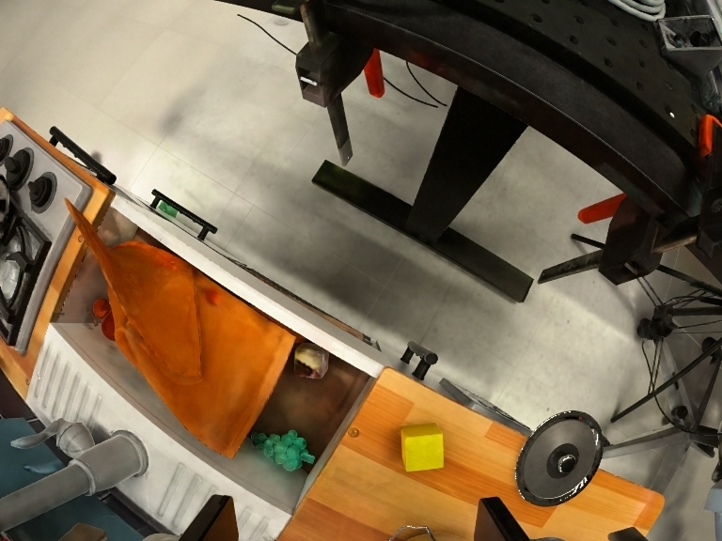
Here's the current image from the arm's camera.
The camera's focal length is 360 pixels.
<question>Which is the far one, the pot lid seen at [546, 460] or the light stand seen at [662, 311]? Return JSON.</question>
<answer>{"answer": "light stand"}</answer>
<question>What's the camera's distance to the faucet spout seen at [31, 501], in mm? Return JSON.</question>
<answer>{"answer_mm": 129}</answer>
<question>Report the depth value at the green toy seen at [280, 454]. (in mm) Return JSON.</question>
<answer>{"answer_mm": 327}</answer>
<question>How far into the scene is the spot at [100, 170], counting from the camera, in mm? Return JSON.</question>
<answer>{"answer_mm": 367}</answer>
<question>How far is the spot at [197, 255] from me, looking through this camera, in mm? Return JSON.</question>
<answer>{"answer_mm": 306}</answer>
